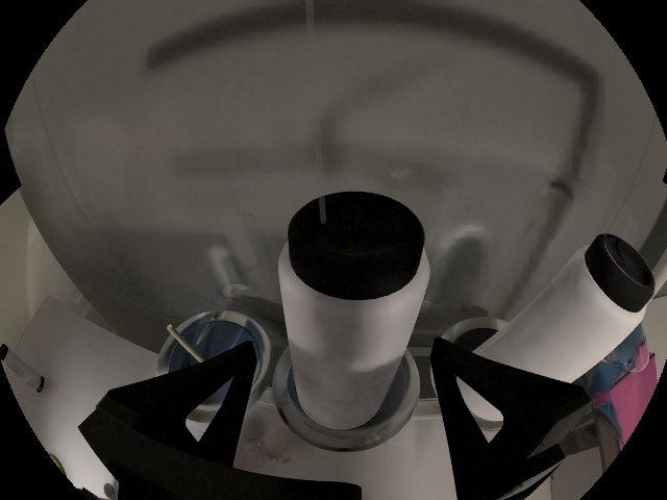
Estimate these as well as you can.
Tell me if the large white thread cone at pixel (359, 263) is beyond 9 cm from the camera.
no
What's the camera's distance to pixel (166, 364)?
approx. 20.1 cm
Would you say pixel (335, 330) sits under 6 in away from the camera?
yes
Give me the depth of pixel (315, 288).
approx. 6.8 cm
